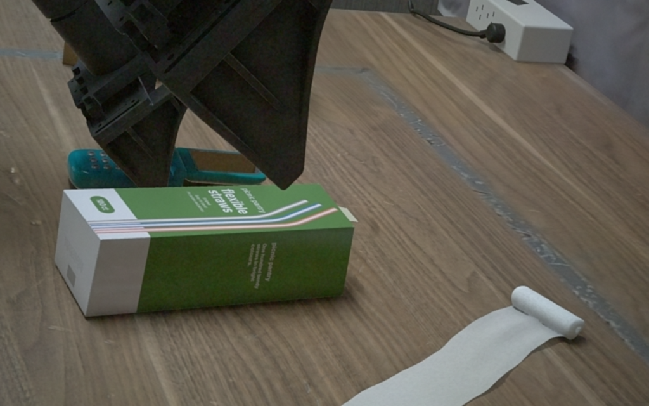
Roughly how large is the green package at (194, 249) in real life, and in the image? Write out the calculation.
True size: about 20.2 cm
Edge pixels: (55, 253), (350, 246)
Size in pixels = sqrt((350 - 55)^2 + (253 - 246)^2) = 295 px
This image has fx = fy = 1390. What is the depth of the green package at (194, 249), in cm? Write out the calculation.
Depth = focal length * true size / size in pixels = 1390 * 20.2 / 295 = 95.2 cm
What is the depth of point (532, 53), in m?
1.58
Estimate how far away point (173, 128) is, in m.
1.03
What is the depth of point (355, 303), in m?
0.98
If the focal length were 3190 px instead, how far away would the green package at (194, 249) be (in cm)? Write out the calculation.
Depth = focal length * true size / size in pixels = 3190 * 20.2 / 295 = 218.4 cm
